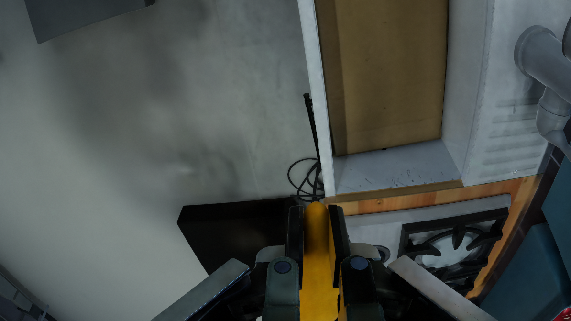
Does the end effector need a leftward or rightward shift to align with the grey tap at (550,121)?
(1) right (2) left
(1) right
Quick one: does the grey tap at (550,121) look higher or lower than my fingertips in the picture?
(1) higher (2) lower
(1) higher
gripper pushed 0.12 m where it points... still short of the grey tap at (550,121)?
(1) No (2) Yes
(1) No
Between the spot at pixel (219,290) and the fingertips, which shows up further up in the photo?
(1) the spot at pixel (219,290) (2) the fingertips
(2) the fingertips
